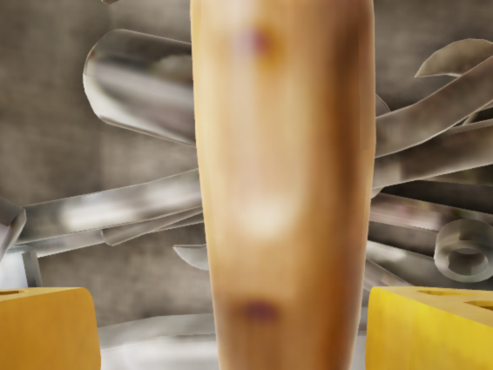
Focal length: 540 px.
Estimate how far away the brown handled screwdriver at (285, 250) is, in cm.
7.5
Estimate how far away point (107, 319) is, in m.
0.135
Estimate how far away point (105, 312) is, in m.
0.134
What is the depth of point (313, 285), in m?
0.069
